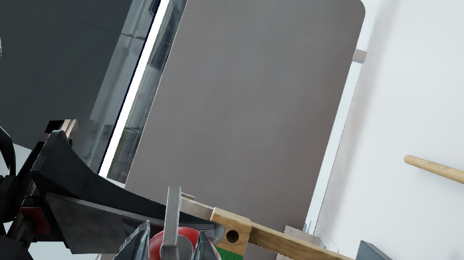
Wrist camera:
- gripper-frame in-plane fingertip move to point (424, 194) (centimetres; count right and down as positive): [18.3, 8.7]
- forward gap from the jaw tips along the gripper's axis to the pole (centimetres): 15.1
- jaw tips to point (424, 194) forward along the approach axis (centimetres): 13.9
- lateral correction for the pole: right
